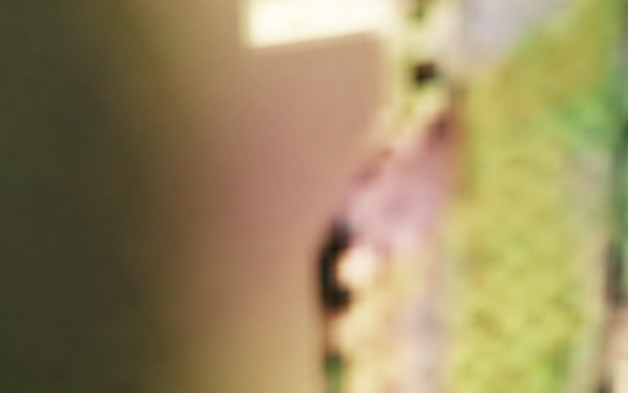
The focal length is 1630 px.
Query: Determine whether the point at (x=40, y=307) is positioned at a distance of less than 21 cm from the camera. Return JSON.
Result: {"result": false}
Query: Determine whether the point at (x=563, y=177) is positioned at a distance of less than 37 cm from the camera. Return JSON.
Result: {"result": false}
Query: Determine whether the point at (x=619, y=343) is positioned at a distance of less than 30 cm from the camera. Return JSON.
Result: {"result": false}
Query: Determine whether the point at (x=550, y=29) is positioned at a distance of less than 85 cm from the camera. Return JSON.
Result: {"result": true}
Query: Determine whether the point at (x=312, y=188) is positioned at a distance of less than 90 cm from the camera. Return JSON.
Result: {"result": true}
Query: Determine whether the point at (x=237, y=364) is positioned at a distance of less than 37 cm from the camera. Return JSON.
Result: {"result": false}
